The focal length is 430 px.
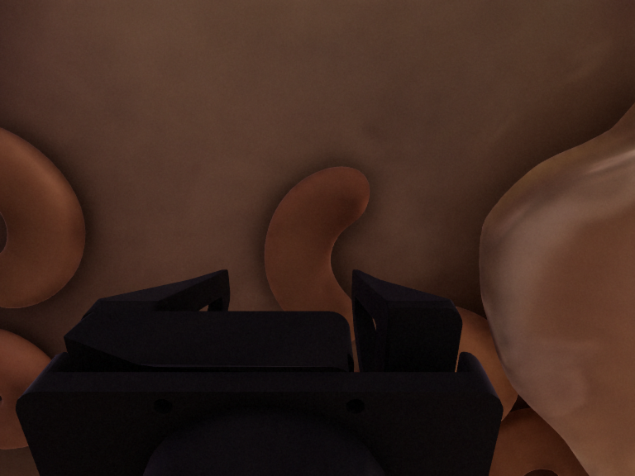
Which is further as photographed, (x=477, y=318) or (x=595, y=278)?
(x=477, y=318)

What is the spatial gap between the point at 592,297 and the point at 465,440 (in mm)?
99

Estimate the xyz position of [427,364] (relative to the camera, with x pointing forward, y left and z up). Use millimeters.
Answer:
(121, -31, -35)

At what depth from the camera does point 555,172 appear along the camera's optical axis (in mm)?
154

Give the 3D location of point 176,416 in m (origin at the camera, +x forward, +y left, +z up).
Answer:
(0.090, 0.030, -0.037)

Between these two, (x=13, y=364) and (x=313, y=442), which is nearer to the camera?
(x=313, y=442)

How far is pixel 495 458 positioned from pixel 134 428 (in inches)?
8.86

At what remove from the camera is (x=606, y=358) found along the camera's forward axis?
171 millimetres

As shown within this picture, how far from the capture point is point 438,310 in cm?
11.4

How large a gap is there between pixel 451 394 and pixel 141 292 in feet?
0.300

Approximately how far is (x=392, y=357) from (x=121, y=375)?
6.9 cm

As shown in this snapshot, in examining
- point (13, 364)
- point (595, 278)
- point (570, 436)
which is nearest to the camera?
point (595, 278)

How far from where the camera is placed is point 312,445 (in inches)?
3.28

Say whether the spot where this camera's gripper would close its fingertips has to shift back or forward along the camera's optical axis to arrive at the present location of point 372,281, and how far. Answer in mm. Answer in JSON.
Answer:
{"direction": "back", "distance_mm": 41}

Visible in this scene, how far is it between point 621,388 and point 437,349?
0.114 metres

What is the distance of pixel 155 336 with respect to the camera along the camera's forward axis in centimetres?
10.6

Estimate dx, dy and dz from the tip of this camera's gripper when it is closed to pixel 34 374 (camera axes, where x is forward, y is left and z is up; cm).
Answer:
(3.8, 14.1, -5.4)

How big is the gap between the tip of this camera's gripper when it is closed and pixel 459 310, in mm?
91

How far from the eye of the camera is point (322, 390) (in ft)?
0.289

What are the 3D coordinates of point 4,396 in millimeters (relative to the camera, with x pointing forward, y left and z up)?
(235, 171, -87)

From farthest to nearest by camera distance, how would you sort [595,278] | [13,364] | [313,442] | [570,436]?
[13,364] → [570,436] → [595,278] → [313,442]

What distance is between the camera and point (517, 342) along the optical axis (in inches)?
6.80

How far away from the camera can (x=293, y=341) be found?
0.334ft

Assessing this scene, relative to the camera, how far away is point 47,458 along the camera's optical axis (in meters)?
0.095

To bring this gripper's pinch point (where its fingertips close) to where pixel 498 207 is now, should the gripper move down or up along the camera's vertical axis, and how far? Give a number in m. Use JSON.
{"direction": "up", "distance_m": 0.032}

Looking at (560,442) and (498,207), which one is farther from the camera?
(560,442)

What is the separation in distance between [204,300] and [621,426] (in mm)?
185
